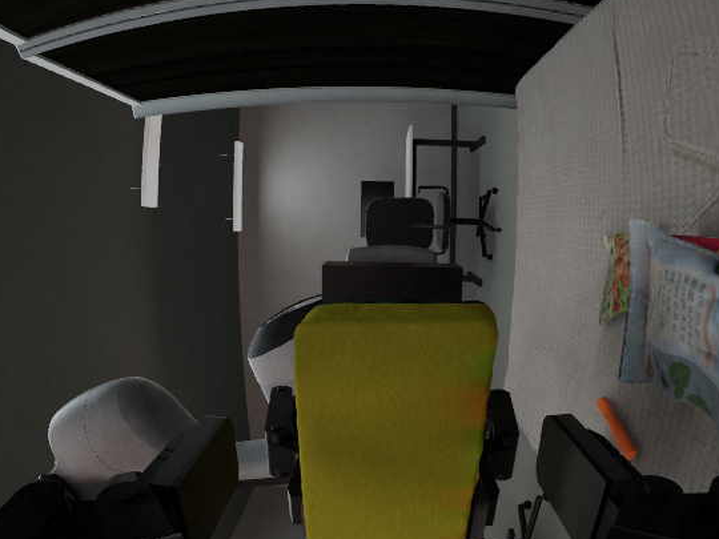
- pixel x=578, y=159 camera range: 469 millimeters
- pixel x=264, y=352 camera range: 371 millimeters
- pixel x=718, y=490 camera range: 56 millimeters
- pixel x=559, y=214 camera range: 535 millimeters
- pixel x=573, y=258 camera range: 492 millimeters
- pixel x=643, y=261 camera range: 255 millimeters
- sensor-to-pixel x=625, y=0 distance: 313 millimeters
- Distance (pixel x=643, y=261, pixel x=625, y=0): 274 millimeters
